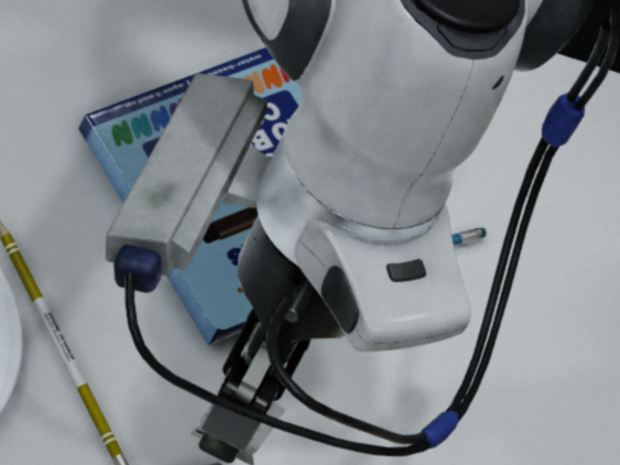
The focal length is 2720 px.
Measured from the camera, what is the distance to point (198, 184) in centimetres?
136.5

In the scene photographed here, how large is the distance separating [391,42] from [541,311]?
20.06 inches

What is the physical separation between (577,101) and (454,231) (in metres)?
0.293

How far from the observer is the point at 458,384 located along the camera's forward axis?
1691mm

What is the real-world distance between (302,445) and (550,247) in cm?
23.6

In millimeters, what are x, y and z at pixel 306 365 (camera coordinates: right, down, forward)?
(-2, 81, 1665)

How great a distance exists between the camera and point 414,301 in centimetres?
133.5

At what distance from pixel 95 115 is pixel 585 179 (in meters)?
0.336

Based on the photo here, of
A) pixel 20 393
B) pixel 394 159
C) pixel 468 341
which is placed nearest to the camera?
pixel 394 159

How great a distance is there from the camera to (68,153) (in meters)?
1.689

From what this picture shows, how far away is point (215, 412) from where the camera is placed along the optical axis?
142.0cm

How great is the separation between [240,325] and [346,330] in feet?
1.051

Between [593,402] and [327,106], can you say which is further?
[593,402]

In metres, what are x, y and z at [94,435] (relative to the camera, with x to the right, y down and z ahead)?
(-0.127, 0.119, 1.599)

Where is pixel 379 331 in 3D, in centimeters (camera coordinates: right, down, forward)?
(3.4, 4.8, 132.1)

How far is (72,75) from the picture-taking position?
171.8cm

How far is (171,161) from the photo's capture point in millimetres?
1380

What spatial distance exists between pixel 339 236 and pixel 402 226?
31 millimetres

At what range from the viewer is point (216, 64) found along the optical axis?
1755mm

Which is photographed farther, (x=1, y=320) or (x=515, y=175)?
(x=515, y=175)

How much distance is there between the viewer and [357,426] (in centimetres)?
133.9

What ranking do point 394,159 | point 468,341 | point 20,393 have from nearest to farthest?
point 394,159, point 20,393, point 468,341

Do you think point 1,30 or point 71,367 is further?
point 1,30
